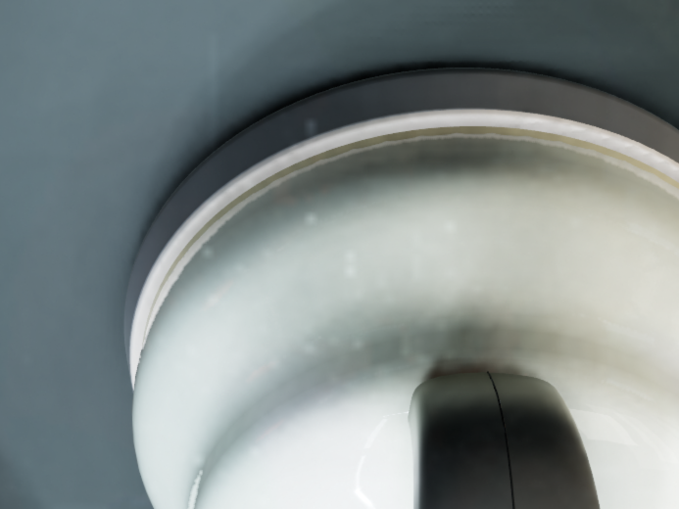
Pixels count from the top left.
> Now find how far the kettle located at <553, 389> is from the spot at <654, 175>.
5.2 centimetres
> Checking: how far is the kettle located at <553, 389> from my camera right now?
20.5 centimetres
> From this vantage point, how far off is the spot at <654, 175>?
23.9 centimetres
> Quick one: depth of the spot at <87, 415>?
30.0 centimetres
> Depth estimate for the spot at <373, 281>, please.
22.1 centimetres
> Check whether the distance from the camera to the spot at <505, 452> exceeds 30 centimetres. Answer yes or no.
no
